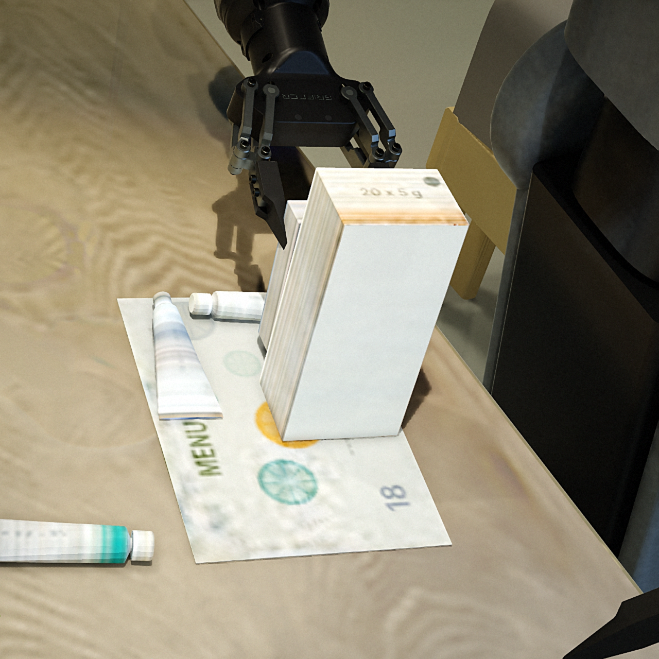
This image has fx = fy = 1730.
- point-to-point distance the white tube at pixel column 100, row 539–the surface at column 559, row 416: 0.361 metres
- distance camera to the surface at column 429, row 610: 0.958 metres
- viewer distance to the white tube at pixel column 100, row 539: 0.918 metres
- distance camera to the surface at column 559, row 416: 1.146 metres
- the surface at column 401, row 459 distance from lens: 1.040 metres
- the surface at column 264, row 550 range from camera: 0.959 metres
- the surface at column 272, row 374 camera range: 1.038 metres
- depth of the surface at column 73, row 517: 0.946 metres
